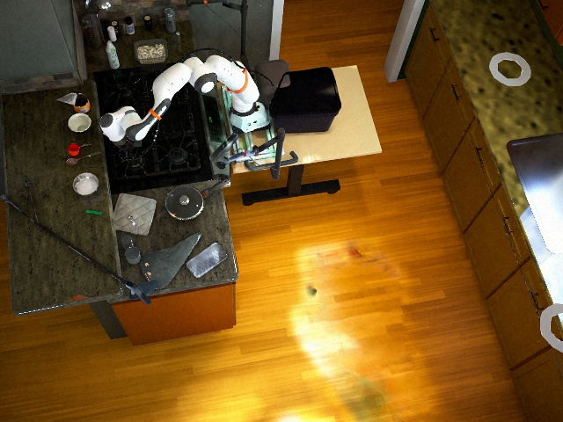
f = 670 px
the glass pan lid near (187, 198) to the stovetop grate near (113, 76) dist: 90 cm
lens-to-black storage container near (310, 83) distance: 370 cm
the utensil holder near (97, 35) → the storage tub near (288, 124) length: 120 cm
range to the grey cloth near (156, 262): 331 cm
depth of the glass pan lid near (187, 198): 340 cm
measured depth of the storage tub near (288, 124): 373 cm
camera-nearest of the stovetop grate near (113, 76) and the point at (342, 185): the stovetop grate near (113, 76)
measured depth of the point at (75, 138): 341 cm
